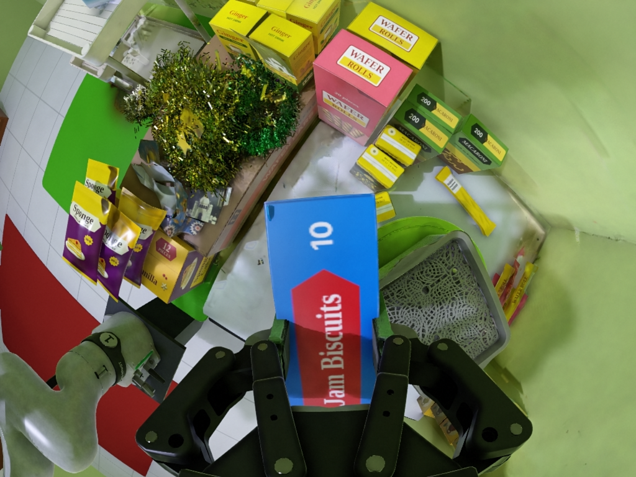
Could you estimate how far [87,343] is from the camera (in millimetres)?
393

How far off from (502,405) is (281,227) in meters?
0.117

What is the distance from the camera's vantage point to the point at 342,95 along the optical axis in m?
0.330

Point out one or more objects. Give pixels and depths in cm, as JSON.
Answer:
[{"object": "pink snack box", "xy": [343, 72], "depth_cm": 28.2}, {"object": "gray container", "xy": [399, 272], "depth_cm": 35.6}]

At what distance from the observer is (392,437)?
0.213 ft

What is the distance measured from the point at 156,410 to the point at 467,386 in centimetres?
11.5

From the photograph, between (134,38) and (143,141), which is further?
(134,38)

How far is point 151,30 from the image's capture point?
19.23 inches

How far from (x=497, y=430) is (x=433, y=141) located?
38.0 centimetres

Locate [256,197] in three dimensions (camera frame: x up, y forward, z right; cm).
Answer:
(7.8, 51.3, -11.7)

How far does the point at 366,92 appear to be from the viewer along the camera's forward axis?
0.285 metres

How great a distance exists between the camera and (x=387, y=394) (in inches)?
3.16

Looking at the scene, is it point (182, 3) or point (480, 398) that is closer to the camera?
point (480, 398)

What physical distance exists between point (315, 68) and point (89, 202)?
0.370m

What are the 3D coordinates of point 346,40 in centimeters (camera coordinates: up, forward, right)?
(24.2, 27.6, 3.5)

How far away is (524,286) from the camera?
490mm

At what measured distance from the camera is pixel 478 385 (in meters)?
0.079

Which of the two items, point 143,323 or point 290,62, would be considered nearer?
point 290,62
